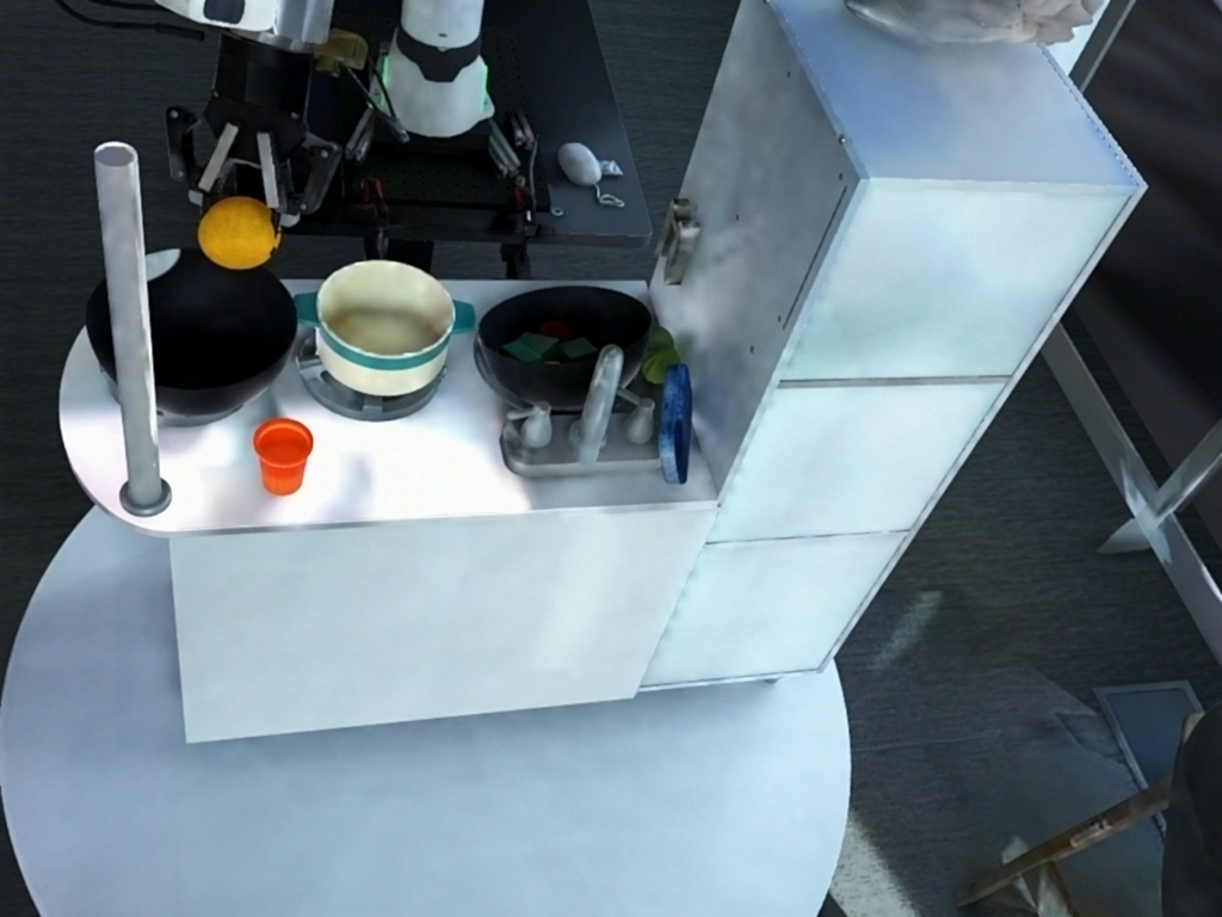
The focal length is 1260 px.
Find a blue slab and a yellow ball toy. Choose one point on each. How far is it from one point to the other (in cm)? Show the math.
Blue slab: pixel (676, 392), depth ≈ 118.1 cm
Yellow ball toy: pixel (239, 232), depth ≈ 102.6 cm
Gap in the image plane ≈ 38.4 cm
Depth gap = 118.1 − 102.6 = 15.5 cm
Distance = √(gap in the image plane² + depth gap²) = √(38.4² + 15.5²) = 41.4 cm
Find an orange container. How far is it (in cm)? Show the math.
Location: (295, 439)
Opposite edges: (277, 418), (296, 491)
Size in the image = √((296 − 277)² + (491 − 418)²) = 75 px
Real size ≈ 6.6 cm
Distance from the camera = focal length × real size ÷ size in the image = 1260 × 6.6 ÷ 75 = 110.9 cm
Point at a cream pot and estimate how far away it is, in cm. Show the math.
Location: (403, 326)
Opposite edges: (322, 362), (444, 289)
Size in the image = √((444 − 322)² + (362 − 289)²) = 142 px
Real size ≈ 13.2 cm
Distance from the camera = focal length × real size ÷ size in the image = 1260 × 13.2 ÷ 142 = 117.1 cm
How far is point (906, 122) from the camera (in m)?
0.977
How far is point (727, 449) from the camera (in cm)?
116.8
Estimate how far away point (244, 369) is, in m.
1.131
